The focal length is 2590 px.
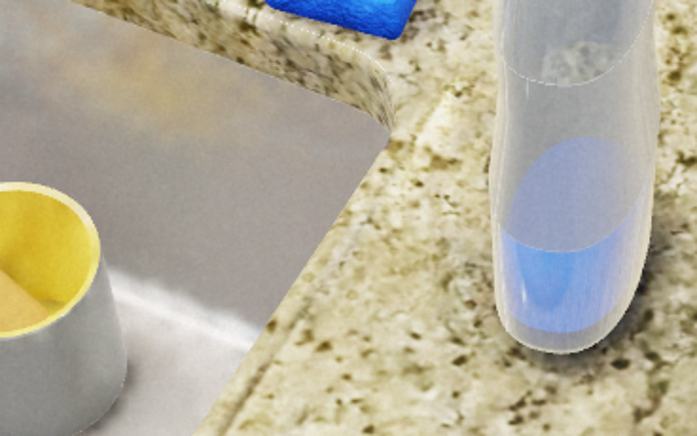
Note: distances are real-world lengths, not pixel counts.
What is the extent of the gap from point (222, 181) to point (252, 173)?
0.023m

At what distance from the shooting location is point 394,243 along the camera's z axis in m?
1.006

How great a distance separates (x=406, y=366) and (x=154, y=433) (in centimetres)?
29.0

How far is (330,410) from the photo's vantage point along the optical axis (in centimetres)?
96.1

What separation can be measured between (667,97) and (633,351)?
0.411ft

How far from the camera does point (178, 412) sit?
124.0 centimetres

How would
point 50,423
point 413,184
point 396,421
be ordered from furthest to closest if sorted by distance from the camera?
1. point 50,423
2. point 413,184
3. point 396,421

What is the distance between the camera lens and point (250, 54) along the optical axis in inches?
43.43

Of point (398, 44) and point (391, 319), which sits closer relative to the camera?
point (391, 319)

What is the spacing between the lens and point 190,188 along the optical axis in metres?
1.212

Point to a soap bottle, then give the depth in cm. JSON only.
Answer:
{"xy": [567, 112], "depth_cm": 85.3}

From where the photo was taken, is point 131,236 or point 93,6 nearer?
point 93,6

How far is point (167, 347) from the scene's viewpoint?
1263 mm

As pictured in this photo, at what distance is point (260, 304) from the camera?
1.254 m

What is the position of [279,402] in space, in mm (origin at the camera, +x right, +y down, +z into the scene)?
(-26, 69, 964)

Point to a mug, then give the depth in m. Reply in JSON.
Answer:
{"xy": [80, 364], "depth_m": 1.193}

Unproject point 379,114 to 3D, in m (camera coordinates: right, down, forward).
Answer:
(0.013, -0.043, 1.083)

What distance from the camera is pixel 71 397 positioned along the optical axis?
1205 millimetres

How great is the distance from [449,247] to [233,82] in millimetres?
172
